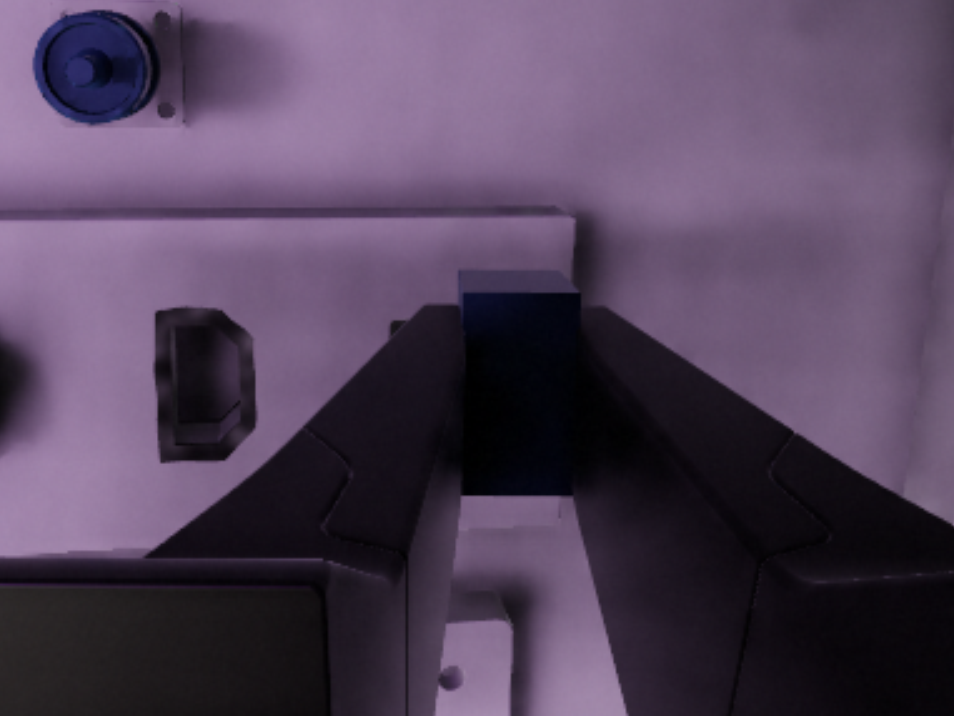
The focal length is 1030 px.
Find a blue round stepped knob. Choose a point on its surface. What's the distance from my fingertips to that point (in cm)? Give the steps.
Where the fingertips would meet: pixel (500, 350), depth ≈ 11.3 cm
Blue round stepped knob: pixel (88, 46), depth ≈ 11.8 cm
Ahead = object depth - fingertip depth = 11.8 - 11.3 = 0.5 cm
Right of the fingertips ≈ -4.7 cm
Down from the fingertips ≈ -3.5 cm
Distance = √(ahead² + right² + down²) = √(0.5² + (-4.7)² + (-3.5)²) = 5.9 cm
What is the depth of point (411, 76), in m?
0.151
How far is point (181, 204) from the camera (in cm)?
15.0
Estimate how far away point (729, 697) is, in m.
0.066
